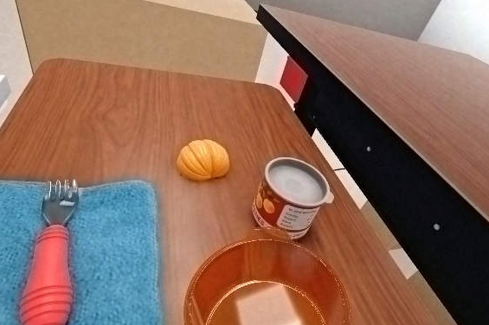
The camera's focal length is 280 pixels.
<question>Find the true width of the orange pumpkin at column 205, row 158. (Unit: inches)</question>
<answer>2.3 inches.</answer>
<question>Which of these is closer to the viewer: the orange pumpkin at column 205, row 158 or the red handled fork at column 48, row 311?</question>
<answer>The red handled fork.</answer>
